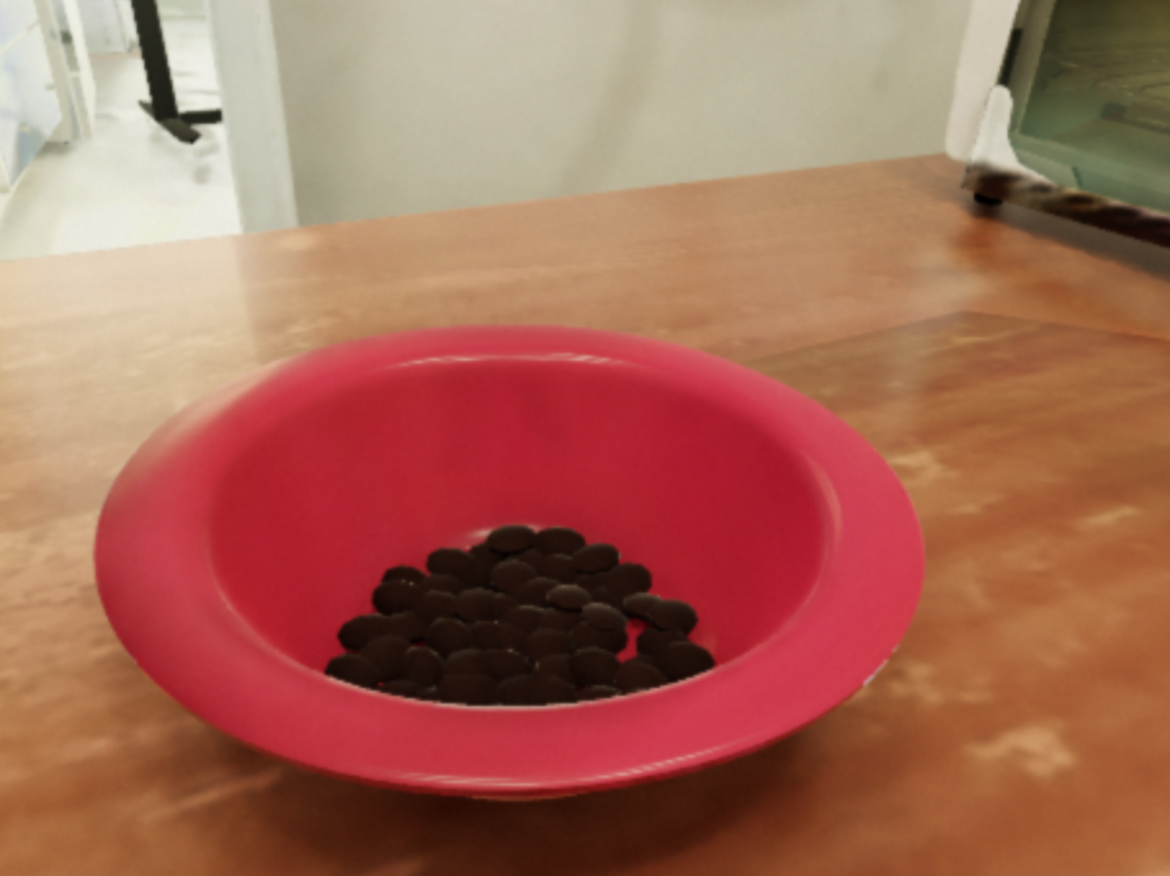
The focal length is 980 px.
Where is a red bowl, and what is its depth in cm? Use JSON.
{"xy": [740, 524], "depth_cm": 22.5}
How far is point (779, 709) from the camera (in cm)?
14.6
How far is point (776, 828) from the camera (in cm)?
18.6
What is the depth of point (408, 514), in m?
0.242
